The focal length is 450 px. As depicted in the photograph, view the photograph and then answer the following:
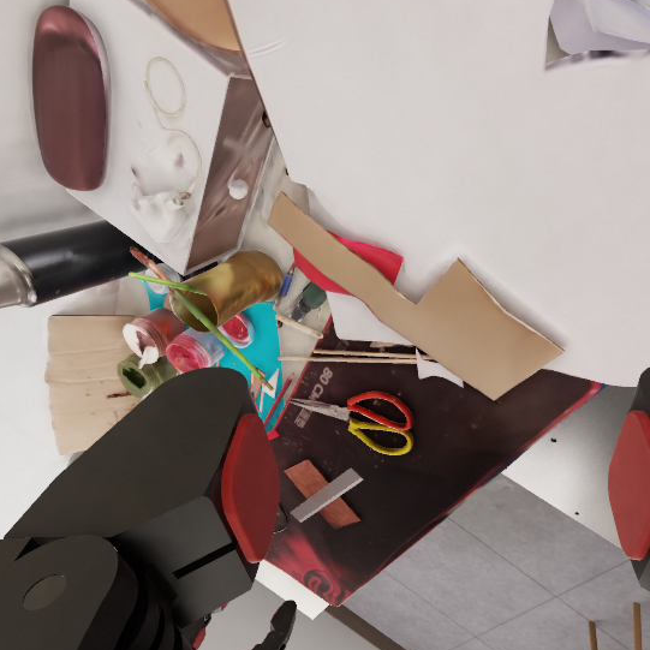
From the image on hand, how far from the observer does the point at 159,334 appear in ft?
2.357

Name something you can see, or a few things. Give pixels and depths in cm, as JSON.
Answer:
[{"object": "desk mat", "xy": [318, 555], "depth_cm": 85.7}, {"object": "brown cardboard cutout", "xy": [495, 350], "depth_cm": 45.1}]

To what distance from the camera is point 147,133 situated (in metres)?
0.503

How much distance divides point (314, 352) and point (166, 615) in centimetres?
53.0

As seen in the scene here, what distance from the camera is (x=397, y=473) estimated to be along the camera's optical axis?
0.646m

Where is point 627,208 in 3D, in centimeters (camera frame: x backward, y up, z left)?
(-31.3, 9.2, -24.0)

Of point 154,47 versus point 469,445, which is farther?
point 469,445

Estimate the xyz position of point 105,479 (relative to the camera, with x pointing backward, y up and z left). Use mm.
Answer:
(-107, -34, 43)

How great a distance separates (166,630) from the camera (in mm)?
96

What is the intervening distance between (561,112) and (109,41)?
1.289ft

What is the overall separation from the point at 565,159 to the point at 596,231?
6.4 cm

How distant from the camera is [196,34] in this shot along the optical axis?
43.7 centimetres

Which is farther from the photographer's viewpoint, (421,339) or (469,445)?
(469,445)

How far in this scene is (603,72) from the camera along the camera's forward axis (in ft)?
0.935

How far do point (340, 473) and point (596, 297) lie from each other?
0.496 m

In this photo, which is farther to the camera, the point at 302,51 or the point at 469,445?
the point at 469,445

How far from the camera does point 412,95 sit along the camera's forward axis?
37.0 cm

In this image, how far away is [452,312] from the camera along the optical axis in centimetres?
45.4
